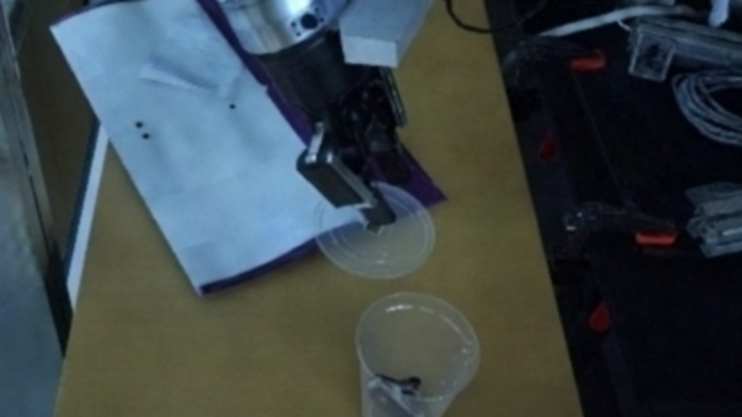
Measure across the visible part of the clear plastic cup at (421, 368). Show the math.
Actual size ≈ 9.1 cm
Edges: (360, 374), (479, 363)
Size in pixels = √((479 - 360)² + (374 - 363)²) = 120 px
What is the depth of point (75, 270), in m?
1.745
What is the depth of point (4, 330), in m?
0.966
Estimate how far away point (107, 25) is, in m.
1.132
